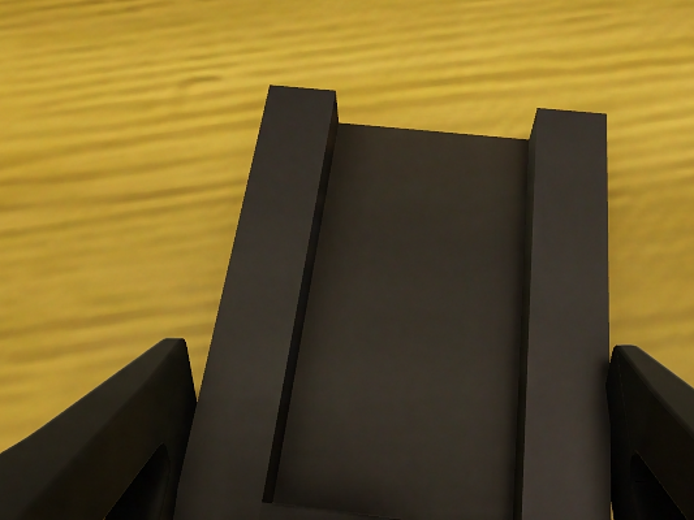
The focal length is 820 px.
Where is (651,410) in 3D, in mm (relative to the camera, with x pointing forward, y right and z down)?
(93, 35, 17)

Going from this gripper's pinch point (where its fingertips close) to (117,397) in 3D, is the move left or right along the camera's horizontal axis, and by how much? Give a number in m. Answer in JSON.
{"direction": "left", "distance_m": 0.033}

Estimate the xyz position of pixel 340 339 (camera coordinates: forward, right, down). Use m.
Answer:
(0.128, -0.001, 0.013)

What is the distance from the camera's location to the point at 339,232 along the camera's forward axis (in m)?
0.14

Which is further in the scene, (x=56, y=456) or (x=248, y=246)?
(x=248, y=246)

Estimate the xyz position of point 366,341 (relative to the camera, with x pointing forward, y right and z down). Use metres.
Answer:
(0.128, 0.003, 0.013)

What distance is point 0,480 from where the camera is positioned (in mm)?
74

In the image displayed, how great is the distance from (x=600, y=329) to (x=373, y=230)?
0.133 feet

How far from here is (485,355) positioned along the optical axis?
0.413 feet

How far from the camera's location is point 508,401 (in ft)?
0.40

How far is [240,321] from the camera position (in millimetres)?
120

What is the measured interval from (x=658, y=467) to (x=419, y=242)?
0.06 metres

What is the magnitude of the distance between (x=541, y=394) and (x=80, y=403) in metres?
0.06

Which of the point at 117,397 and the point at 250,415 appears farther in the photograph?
the point at 250,415

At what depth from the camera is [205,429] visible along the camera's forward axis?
11.3 cm

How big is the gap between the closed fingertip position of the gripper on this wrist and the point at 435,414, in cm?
1.1

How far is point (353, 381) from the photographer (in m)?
0.12

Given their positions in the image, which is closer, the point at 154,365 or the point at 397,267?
the point at 154,365

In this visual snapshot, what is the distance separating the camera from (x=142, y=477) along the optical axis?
0.10 metres

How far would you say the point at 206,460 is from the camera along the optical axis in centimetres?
11.1

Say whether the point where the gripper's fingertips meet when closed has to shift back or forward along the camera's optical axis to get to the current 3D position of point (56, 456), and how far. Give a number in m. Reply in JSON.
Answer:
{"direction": "back", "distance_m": 0.037}

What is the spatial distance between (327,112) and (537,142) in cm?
3.5

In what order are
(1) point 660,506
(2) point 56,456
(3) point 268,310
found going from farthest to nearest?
(3) point 268,310 > (1) point 660,506 > (2) point 56,456

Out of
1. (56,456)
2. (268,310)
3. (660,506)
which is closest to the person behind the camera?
(56,456)

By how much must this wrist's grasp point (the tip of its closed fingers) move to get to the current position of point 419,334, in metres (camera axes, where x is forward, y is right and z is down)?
(0.012, 0.004, -0.004)

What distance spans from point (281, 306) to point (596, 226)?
0.05m
